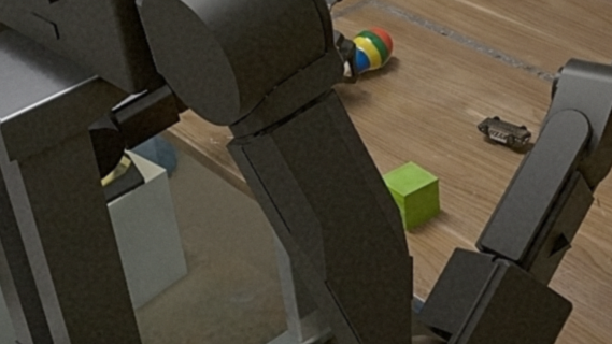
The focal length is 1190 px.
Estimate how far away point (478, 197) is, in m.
1.503
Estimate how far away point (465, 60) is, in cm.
180.2
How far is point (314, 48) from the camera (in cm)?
94.1
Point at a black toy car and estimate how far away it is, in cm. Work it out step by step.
Location: (514, 134)
Edge pixels: (478, 124), (528, 140)
Apparent size = √((528 − 478)² + (140 − 124)²) = 52 px
Real size ≈ 7.4 cm
Depth = focal length × real size ÷ apparent size = 1190 × 7.4 ÷ 52 = 169.3 cm
